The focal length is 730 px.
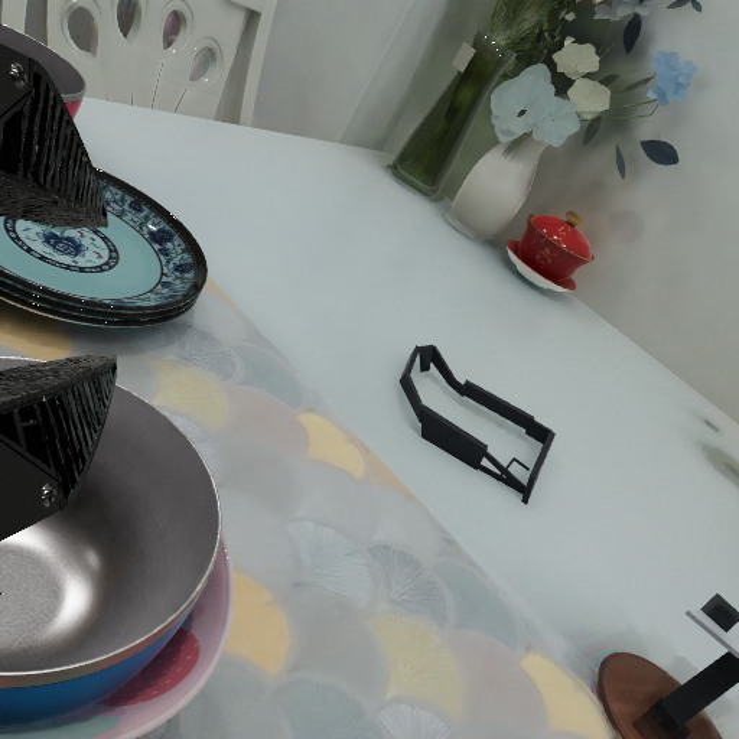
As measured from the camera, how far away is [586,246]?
98.6 centimetres

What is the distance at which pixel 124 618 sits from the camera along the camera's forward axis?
0.823 feet

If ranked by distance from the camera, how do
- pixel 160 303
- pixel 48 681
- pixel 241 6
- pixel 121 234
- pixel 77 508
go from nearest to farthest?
pixel 48 681
pixel 77 508
pixel 160 303
pixel 121 234
pixel 241 6

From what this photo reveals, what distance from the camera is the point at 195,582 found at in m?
0.24

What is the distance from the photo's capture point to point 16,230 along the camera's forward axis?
0.44 meters

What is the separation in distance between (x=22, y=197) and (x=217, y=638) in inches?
5.90

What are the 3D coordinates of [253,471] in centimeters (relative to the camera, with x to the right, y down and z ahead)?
(-6.5, 5.7, 40.7)

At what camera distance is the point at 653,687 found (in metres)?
0.43

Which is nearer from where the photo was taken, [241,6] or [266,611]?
[266,611]

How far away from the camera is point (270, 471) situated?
1.359 feet

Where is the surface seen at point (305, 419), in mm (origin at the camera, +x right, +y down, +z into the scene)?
(-42, 32, 472)

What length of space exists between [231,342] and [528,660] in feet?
0.90

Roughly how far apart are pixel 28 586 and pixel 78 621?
2.3cm

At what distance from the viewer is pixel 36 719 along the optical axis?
0.20m

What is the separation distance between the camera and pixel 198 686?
21.0cm

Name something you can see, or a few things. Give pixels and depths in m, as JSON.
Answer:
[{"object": "red tea cup", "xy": [560, 260], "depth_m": 0.976}, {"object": "phone stand", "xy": [668, 712], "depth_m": 0.395}, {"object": "green glass vase", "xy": [426, 153], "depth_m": 1.044}, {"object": "red container", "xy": [569, 234], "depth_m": 0.974}, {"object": "white vase", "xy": [503, 179], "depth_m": 1.013}, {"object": "turquoise floral plate", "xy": [25, 303], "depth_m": 0.386}]

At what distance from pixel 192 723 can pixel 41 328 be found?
23.7 centimetres

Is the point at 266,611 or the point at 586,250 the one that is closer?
the point at 266,611
